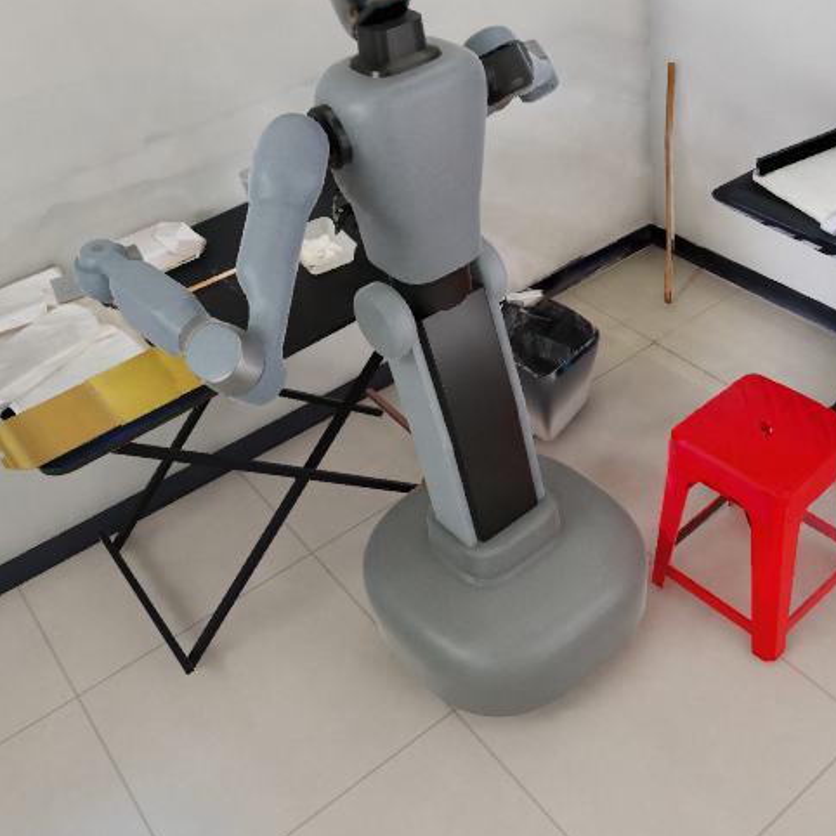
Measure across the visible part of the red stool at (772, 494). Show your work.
Real size ≈ 50.6 cm
Edges: (699, 598), (832, 410)
Size in the image = sqrt((832 - 699)^2 + (598 - 410)^2) = 230 px
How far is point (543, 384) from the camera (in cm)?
260.8
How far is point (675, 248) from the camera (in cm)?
346.7
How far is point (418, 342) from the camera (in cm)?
184.5
